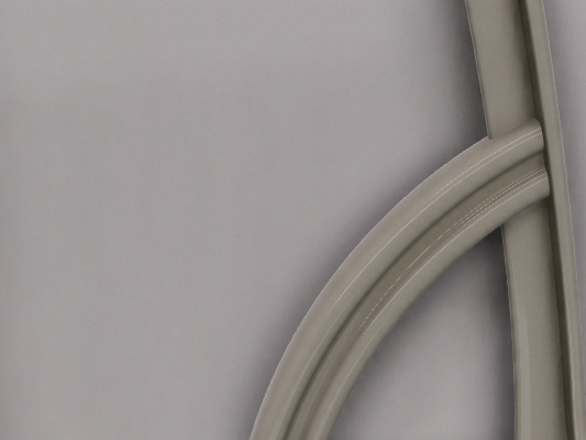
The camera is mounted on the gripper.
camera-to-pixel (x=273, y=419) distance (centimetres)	11
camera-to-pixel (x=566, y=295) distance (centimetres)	11
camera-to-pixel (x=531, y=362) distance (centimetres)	11
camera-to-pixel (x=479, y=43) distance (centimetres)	10
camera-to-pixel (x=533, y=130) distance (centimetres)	10
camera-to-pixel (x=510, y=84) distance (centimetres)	10
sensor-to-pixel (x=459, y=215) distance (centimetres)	10
